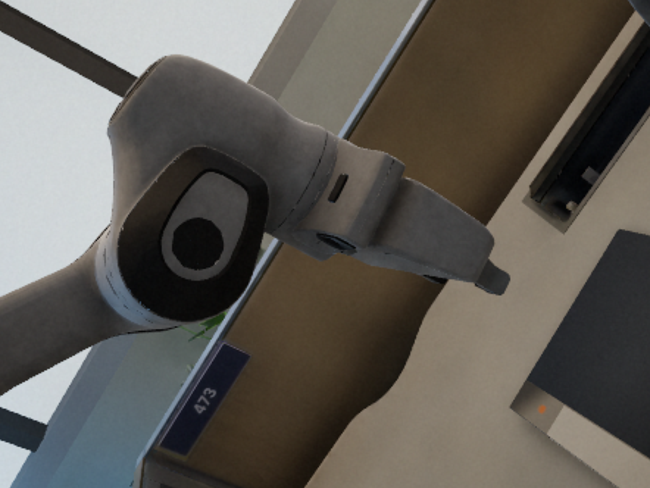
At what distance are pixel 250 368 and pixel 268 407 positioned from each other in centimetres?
8.3

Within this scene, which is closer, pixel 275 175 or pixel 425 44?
pixel 275 175

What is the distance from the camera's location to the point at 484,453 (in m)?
0.90

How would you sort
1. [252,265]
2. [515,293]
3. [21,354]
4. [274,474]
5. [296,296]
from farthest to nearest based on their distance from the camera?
[274,474]
[296,296]
[515,293]
[21,354]
[252,265]

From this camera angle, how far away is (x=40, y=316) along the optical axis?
20.75 inches

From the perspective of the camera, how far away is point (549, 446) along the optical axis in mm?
805

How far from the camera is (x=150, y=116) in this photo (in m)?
0.47

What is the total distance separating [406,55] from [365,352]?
48.7 centimetres

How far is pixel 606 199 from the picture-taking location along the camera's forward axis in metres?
0.92

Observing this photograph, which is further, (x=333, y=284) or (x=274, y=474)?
(x=274, y=474)

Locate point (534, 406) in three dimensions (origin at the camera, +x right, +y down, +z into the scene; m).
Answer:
(0.237, 0.183, 0.825)

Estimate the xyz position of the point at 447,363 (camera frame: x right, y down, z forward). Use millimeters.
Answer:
(178, 174, 1063)

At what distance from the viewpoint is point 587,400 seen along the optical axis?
761 millimetres

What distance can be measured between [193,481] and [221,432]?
98 millimetres

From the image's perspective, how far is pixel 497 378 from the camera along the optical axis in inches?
37.12

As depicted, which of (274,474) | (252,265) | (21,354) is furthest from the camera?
(274,474)

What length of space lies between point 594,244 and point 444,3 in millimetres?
411

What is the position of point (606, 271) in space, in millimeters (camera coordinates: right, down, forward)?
(324, 31, 841)

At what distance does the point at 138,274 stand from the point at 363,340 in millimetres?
806

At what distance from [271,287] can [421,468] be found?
364mm

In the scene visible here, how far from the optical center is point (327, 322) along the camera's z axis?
3.946 feet

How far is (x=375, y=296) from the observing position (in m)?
1.20

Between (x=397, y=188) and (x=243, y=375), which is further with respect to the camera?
(x=243, y=375)
